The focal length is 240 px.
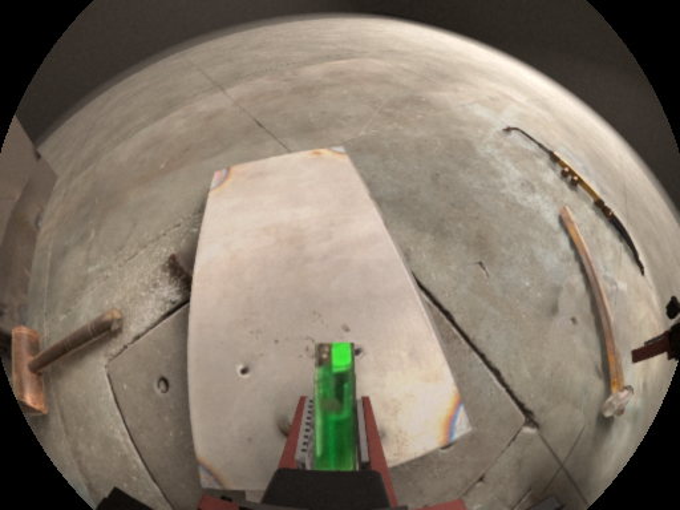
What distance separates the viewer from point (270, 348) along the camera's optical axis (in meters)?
0.17

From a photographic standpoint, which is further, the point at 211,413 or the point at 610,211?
the point at 610,211

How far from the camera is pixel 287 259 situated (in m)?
0.22

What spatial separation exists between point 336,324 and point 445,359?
0.09 metres

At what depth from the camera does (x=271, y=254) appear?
0.731 ft

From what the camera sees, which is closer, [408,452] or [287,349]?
[408,452]

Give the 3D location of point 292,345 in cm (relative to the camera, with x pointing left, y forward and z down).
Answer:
(3.5, 17.0, 6.7)

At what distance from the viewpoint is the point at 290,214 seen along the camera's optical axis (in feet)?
0.84

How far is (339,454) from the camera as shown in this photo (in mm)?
98

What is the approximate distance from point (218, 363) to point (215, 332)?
0.086 feet

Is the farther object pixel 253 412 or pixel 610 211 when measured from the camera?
pixel 610 211

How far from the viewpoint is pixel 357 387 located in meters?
0.15

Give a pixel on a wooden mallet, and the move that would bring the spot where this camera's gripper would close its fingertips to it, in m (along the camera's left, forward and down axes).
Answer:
(112, 319), offset (0.281, 0.091, -0.002)

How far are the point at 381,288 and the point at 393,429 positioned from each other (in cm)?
11.2

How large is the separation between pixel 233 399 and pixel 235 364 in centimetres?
2.7

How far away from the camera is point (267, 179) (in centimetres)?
29.8

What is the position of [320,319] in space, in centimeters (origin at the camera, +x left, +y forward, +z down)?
(1.5, 18.3, 5.0)

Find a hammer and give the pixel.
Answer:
(598, 284)

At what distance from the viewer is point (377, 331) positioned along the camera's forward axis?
0.18 meters

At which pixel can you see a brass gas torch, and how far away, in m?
(607, 211), 0.343 m
